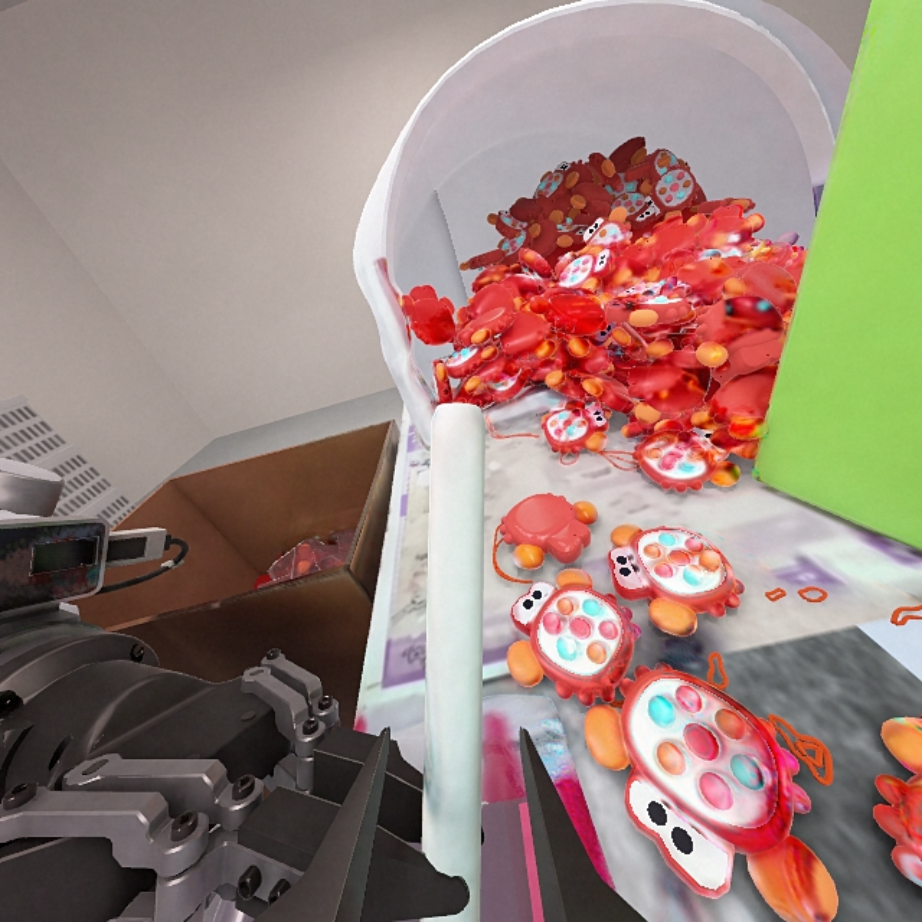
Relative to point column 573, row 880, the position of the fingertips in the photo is higher.
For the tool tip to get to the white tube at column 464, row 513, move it 0.2 centimetres right, 5.3 centimetres up and 1.4 centimetres forward.
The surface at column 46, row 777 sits 10.6 centimetres from the camera.
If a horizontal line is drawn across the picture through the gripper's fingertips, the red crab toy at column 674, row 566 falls above it.
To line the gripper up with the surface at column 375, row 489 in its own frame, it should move 13.3 centimetres left and 6.2 centimetres down.
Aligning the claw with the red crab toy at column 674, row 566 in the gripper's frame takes 19.1 centimetres right and 6.6 centimetres down.
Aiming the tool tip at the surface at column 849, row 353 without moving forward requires 31.5 centimetres right and 11.6 centimetres up.
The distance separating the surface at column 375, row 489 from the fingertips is 44.3 centimetres.
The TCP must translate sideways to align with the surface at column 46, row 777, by 13.5 centimetres left.
